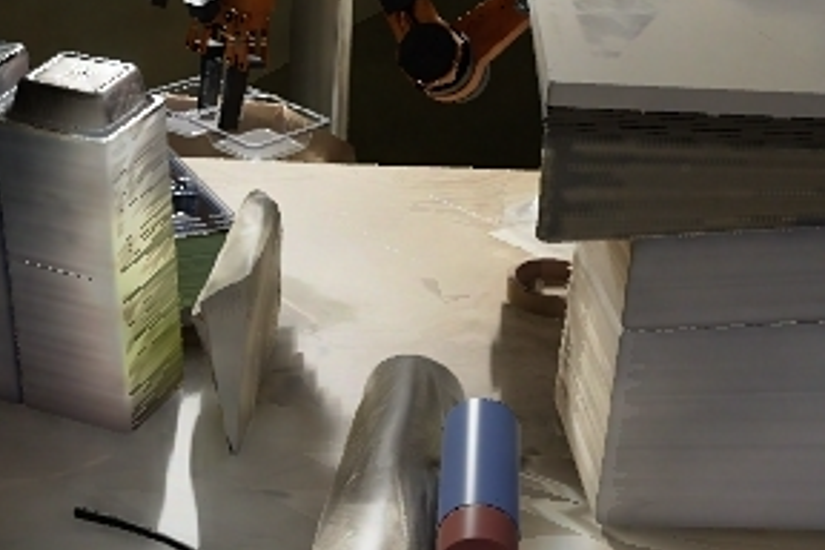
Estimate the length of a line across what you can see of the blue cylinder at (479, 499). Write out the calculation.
Real size ≈ 5.4 cm
Opposite edges: (438, 499), (520, 499)
Size in the image = 520 - 438 = 82 px
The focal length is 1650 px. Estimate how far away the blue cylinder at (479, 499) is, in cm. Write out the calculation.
Distance = focal length · real size / size in the image = 1650 · 5.4 / 82 = 108.7 cm
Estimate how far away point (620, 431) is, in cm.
121.5
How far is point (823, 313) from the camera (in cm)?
119.6
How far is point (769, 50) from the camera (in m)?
1.15
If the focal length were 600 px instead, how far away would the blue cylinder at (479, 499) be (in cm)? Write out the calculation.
Distance = focal length · real size / size in the image = 600 · 5.4 / 82 = 39.5 cm
